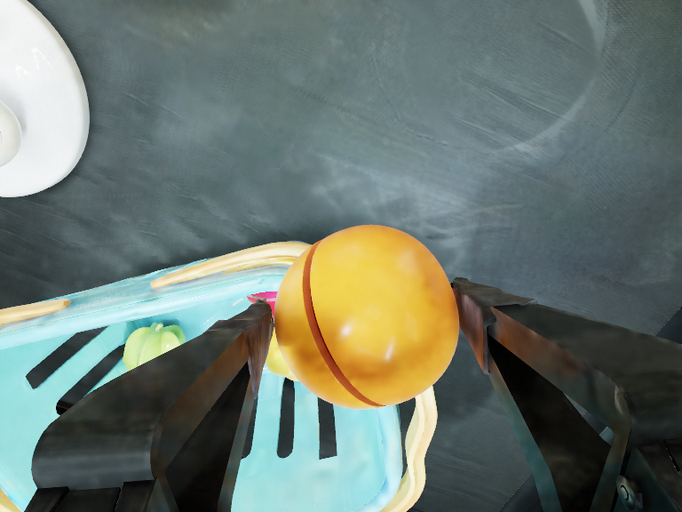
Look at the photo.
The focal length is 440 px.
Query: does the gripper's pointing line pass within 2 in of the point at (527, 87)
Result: No.
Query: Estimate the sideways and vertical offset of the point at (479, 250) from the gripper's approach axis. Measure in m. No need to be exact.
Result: 0.10 to the right / 0.07 down
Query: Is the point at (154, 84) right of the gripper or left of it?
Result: left
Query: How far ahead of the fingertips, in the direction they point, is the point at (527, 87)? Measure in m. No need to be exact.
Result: 0.17
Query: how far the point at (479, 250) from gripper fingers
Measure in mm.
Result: 204
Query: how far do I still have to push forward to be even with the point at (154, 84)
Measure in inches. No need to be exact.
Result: 7
